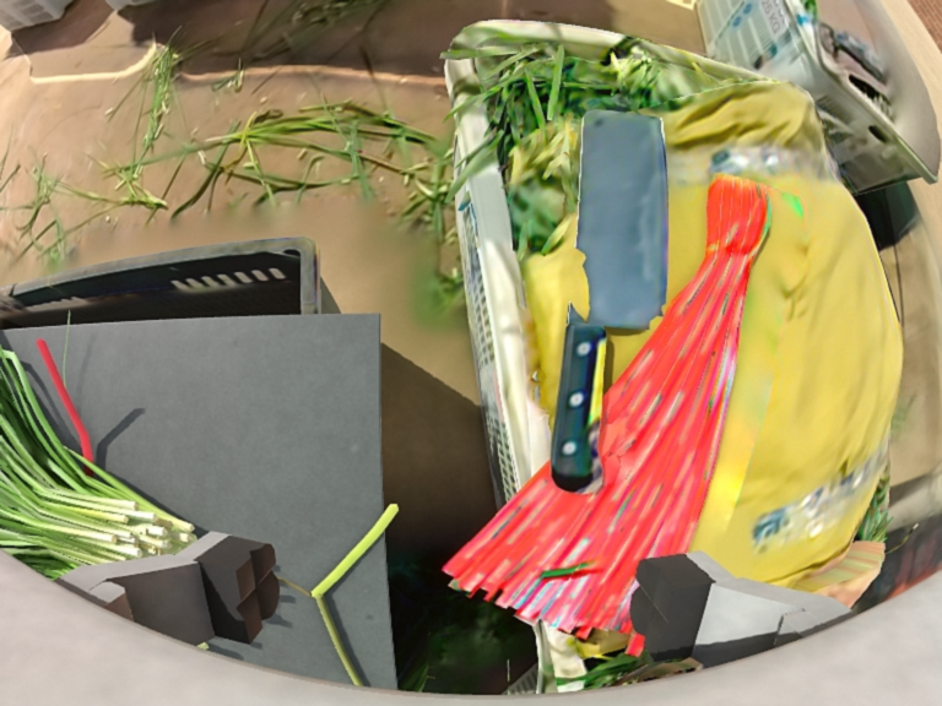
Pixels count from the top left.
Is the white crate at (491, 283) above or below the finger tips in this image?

above

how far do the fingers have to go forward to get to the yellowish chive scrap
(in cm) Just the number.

21.2

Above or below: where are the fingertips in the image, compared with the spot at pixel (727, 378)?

below

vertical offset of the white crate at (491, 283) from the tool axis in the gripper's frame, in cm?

up by 9.9

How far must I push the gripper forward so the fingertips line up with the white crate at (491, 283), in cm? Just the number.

20.9

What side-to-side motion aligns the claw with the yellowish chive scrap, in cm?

left by 9.2

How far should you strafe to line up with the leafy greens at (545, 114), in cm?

right by 6.4

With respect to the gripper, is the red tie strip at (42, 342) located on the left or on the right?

left

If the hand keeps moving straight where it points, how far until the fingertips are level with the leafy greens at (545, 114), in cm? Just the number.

21.7

